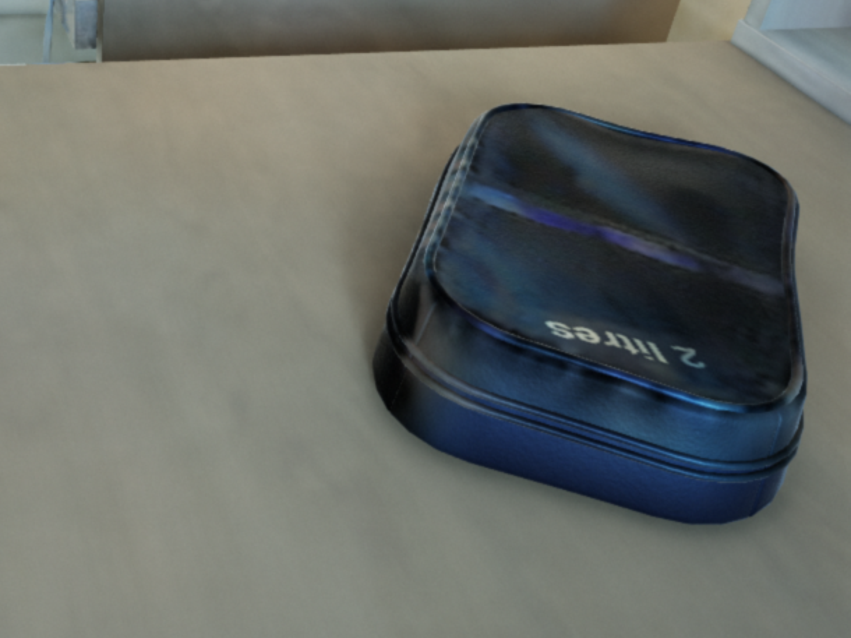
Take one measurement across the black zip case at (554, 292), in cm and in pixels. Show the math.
Physical size ≈ 14.5 cm
Opposite edges: (411, 250), (806, 366)
Apparent size = √((806 - 411)² + (366 - 250)²) = 412 px
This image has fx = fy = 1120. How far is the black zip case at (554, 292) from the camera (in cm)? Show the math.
Distance from the camera = focal length · physical size / apparent size = 1120 · 14.5 / 412 = 39.4 cm
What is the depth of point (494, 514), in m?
0.373
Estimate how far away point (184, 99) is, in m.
0.582
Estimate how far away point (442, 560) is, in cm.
35.4
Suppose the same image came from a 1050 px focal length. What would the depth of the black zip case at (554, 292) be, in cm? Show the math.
Distance from the camera = focal length · physical size / apparent size = 1050 · 14.5 / 412 = 37.0 cm
